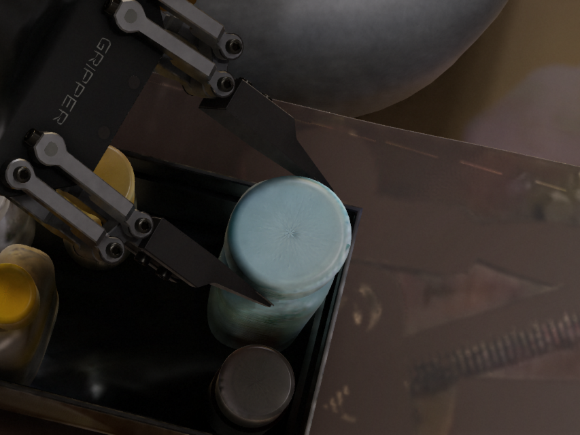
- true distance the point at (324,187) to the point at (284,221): 2 cm
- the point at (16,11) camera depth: 63 cm
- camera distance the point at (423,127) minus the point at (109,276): 90 cm
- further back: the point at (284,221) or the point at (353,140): The point at (353,140)
